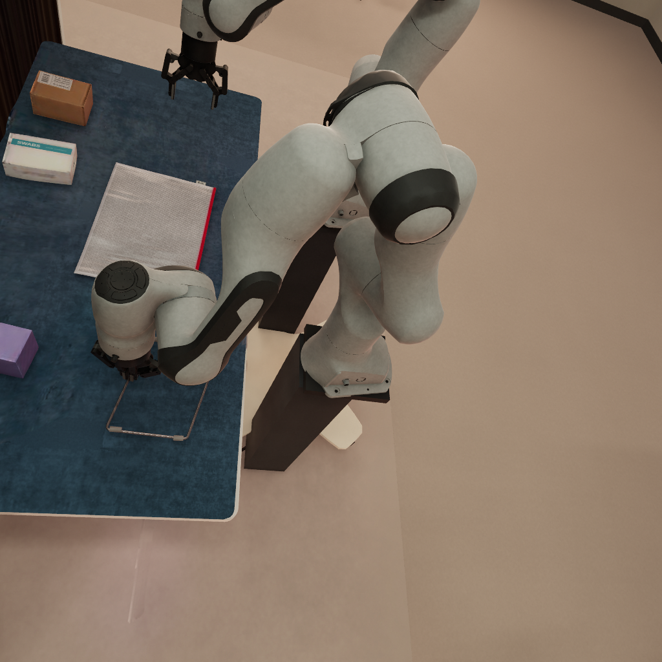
### How long would a straight line from the brown cardboard box seen at (69, 98) to the spot at (271, 412) be? In feet, please. Number only.
3.1

### Which of the two, the spot at (284, 172) or the brown cardboard box seen at (69, 98), is further from the camera?
brown cardboard box seen at (69, 98)

### In this picture, how far from the camera is the spot at (271, 412)? In feet, please. Number only.
4.6

### The spot at (16, 27) is how far from the camera? In feet, please. Number only.
4.6

### I'd like to know which is nearer the camera: the spot at (316, 234) or the spot at (302, 181).
spot at (302, 181)

### Depth reading at the spot at (60, 108)? In feet, please. Number only.
4.1

